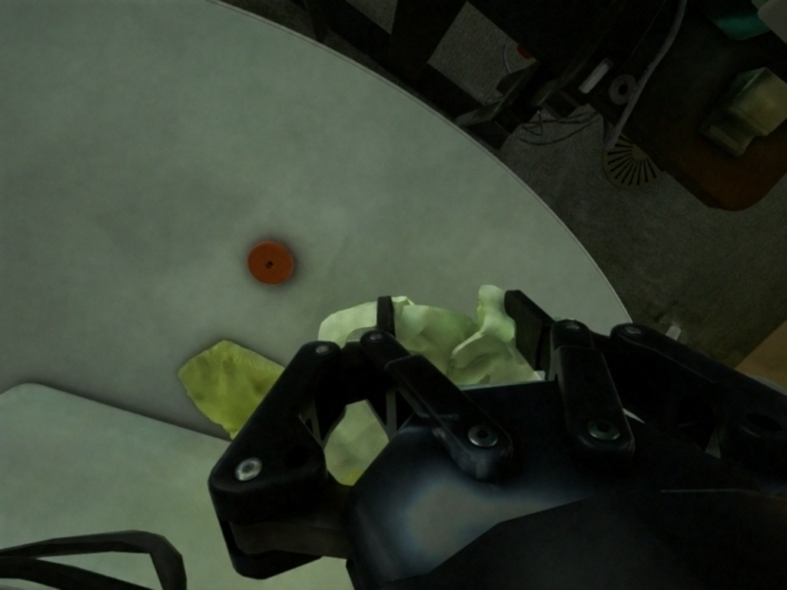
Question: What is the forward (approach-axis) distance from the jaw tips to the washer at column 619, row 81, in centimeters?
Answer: Moving straight along its axis, the tool tip reaches the level of the washer at column 619, row 81 after 12.6 cm.

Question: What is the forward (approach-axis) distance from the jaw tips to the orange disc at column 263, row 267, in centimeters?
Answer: Moving straight along its axis, the tool tip reaches the level of the orange disc at column 263, row 267 after 13.3 cm.

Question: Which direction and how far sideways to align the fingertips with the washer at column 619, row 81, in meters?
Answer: Seen from the wrist camera, the washer at column 619, row 81 is offset from the fingertips by 0.142 m to the right.

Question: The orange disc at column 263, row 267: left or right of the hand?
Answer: To grasp the orange disc at column 263, row 267, the jaws have to slide left.

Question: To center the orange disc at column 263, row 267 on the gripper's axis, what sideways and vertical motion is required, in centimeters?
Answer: To line the gripper up with the orange disc at column 263, row 267 in its own frame, it should move 12.9 cm to the left and 2.1 cm down.

